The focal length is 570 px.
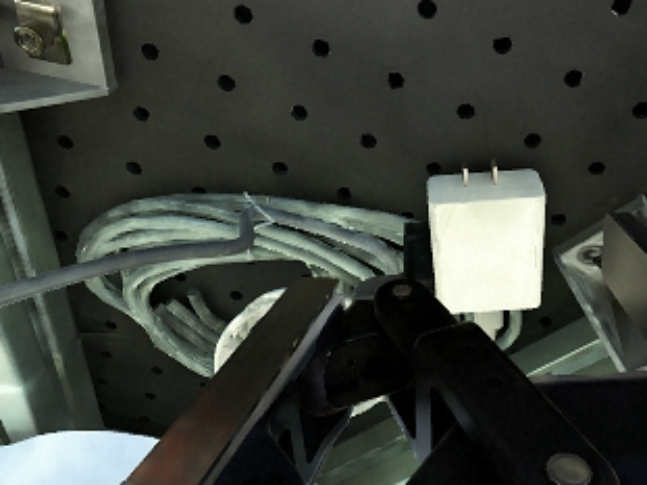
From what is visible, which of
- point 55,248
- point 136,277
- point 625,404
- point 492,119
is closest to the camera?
point 625,404

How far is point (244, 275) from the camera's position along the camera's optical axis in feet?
0.83

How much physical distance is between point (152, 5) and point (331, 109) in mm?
62

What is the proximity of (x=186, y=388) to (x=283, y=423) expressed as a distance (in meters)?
0.23

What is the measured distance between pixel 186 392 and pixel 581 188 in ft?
0.76

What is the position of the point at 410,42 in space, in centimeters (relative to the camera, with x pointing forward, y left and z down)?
(16.8, -2.7, -6.2)

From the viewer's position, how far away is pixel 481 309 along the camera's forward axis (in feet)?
0.66

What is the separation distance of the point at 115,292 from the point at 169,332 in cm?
3.1

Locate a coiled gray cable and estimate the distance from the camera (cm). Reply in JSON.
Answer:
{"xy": [184, 236], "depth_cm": 21.6}

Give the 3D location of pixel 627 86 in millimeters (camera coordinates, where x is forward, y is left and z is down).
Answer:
(160, -94, -48)

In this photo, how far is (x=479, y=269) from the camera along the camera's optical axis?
19.1 cm

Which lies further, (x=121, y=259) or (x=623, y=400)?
(x=121, y=259)

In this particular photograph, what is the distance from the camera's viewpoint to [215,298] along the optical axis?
0.877ft

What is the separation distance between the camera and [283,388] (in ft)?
0.32

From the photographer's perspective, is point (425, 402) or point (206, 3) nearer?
point (425, 402)

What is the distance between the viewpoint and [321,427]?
12.0 cm

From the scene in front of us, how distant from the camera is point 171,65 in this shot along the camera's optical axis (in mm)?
193

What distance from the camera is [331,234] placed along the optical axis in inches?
7.93
